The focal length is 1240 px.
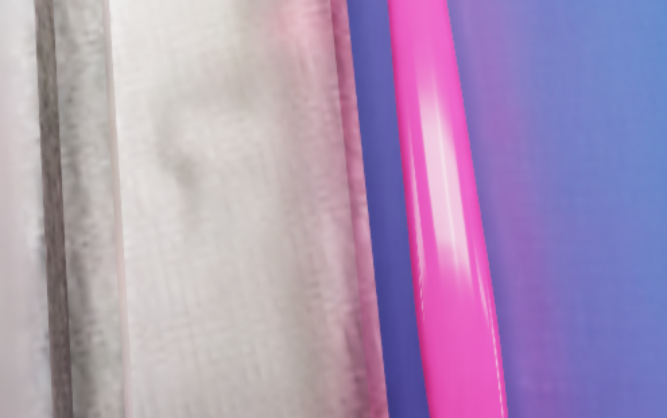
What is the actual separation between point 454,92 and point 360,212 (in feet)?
0.104

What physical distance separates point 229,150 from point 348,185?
14 millimetres

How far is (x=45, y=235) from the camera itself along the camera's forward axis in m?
0.141

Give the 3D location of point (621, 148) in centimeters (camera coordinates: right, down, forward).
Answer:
(3.8, -0.8, 16.6)

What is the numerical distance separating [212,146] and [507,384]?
51mm

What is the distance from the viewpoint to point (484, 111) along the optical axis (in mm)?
167

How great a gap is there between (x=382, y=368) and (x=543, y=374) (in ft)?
0.101

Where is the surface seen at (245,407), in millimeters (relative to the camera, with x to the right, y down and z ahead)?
(-10, 22, 138)

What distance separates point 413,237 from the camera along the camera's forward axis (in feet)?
0.536

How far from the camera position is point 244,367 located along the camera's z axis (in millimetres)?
138

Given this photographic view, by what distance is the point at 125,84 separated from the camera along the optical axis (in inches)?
5.65

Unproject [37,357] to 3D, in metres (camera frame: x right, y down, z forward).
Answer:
(-0.033, 0.017, 0.139)

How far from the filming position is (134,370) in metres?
0.138

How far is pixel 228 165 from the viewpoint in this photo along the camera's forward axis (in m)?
0.142

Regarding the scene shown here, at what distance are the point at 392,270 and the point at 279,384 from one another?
3.1 cm

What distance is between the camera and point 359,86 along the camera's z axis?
16.8cm

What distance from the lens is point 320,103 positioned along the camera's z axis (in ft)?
0.469
